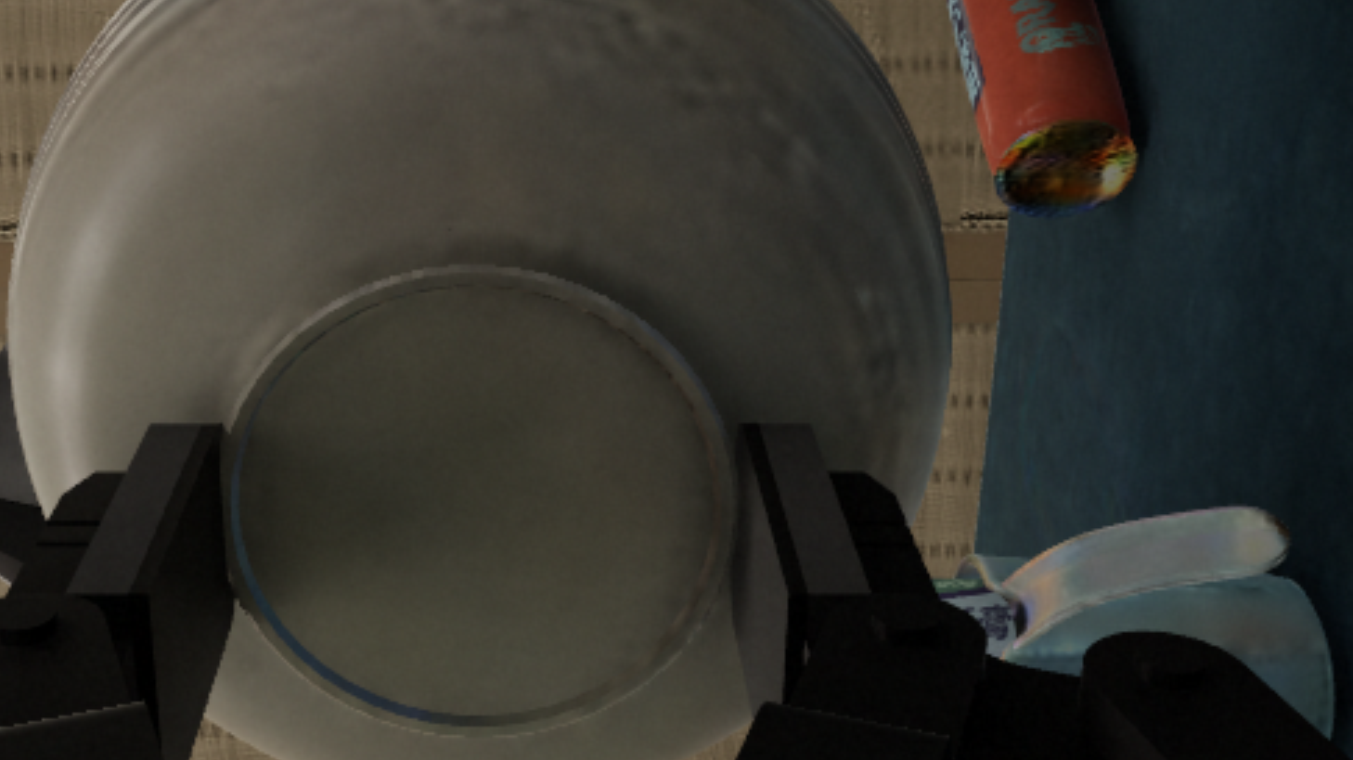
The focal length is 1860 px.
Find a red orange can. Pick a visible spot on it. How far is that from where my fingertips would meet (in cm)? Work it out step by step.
Where the fingertips would meet: pixel (481, 527), depth ≈ 18.2 cm
Red orange can: pixel (1078, 143), depth ≈ 71.8 cm
Ahead = object depth - fingertip depth = 71.8 - 18.2 = 53.6 cm
Right of the fingertips ≈ 21.5 cm
Down from the fingertips ≈ -8.9 cm
Straight-line distance = √(ahead² + right² + down²) = √(53.6² + 21.5² + (-8.9)²) = 58.4 cm
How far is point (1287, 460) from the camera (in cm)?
58.6
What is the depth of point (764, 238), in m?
0.182
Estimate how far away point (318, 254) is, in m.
0.178
